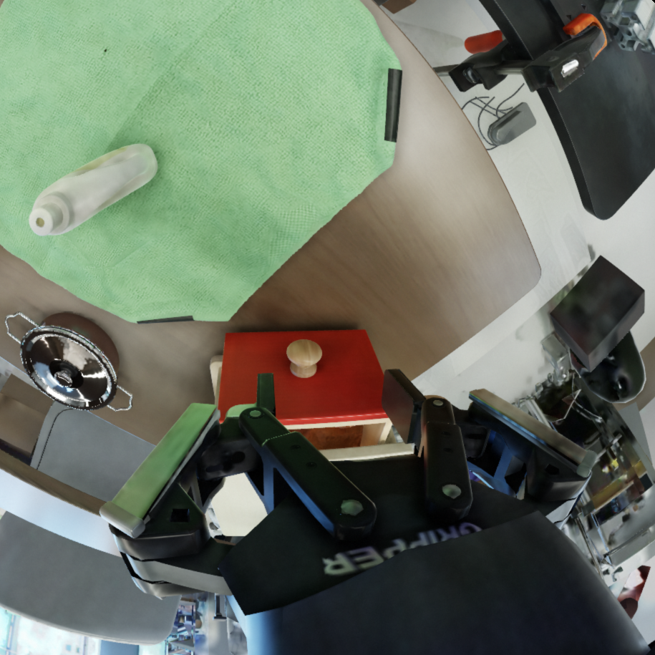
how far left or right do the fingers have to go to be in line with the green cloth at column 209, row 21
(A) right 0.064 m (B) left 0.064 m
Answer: (B) left 0.064 m
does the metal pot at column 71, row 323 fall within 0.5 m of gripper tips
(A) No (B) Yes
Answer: (B) Yes
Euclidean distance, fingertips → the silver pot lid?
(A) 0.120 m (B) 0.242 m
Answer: (B) 0.242 m
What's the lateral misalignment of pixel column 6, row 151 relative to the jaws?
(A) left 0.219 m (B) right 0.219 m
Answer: (A) left 0.219 m
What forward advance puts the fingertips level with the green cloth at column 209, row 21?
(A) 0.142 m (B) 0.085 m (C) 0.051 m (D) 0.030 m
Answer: (D) 0.030 m
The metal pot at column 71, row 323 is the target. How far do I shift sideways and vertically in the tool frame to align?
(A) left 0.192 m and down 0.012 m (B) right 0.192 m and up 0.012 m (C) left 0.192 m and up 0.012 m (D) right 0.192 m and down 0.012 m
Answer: (C) left 0.192 m and up 0.012 m
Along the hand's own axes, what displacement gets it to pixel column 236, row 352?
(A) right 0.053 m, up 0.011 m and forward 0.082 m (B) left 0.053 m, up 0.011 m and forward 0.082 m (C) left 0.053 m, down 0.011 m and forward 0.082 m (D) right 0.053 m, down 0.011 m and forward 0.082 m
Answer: (C) left 0.053 m, down 0.011 m and forward 0.082 m
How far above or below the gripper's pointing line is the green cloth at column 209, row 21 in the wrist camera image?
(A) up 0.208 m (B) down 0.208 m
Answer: (A) up 0.208 m
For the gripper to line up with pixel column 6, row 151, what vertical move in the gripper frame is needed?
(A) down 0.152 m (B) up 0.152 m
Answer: (B) up 0.152 m
